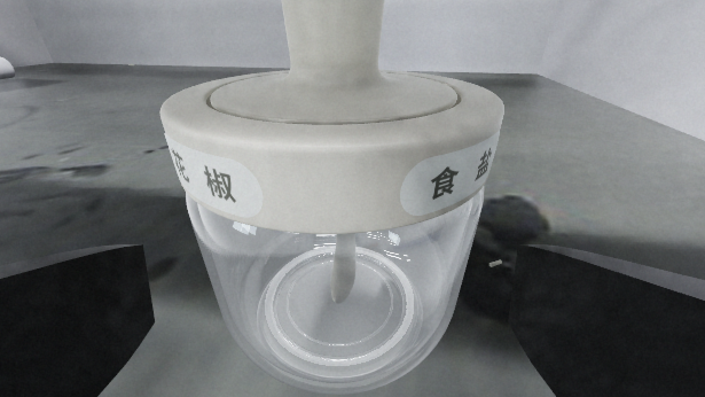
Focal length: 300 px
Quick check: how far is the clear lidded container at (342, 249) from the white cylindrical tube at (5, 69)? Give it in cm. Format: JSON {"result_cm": 86.2}
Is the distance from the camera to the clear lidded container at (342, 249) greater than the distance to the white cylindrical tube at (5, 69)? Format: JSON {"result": false}
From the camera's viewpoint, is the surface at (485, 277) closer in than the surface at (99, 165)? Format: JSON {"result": true}
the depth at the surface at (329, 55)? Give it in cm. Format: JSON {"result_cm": 6.1}
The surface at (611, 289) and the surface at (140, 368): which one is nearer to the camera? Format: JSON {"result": "surface at (611, 289)"}
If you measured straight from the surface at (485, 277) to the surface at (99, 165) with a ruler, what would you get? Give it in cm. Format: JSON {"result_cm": 27.9}
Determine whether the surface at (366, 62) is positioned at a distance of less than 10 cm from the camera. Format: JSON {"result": true}
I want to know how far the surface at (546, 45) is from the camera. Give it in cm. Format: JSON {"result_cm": 60.0}
